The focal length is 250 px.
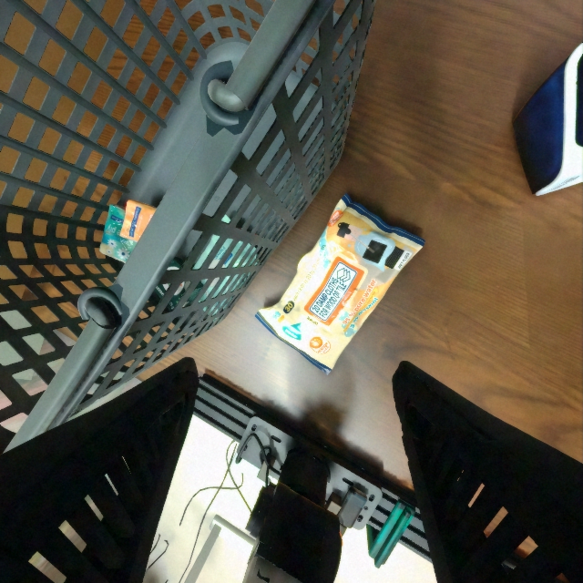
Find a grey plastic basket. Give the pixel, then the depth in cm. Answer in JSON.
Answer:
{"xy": [224, 147], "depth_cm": 9.0}

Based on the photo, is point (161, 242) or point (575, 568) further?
point (161, 242)

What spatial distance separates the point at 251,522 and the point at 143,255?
0.885 ft

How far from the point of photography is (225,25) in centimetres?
30.1

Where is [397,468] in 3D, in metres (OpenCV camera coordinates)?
(0.150, 0.250, 0.351)

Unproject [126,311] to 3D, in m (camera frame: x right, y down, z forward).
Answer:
(-0.069, 0.009, 0.104)

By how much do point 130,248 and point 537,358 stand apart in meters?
0.56

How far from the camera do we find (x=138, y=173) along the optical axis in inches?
14.34

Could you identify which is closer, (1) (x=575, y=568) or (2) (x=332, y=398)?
(1) (x=575, y=568)

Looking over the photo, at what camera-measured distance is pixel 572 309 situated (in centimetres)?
29.6

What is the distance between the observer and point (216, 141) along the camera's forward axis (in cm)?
9.1

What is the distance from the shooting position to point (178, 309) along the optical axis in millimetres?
182

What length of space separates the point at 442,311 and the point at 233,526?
156.8 centimetres

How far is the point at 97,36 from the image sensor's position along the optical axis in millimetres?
389

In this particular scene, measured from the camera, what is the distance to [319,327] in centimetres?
32.6

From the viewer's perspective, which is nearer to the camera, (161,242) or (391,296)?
(161,242)

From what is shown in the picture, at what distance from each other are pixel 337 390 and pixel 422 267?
0.683 feet

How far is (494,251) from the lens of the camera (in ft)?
1.01
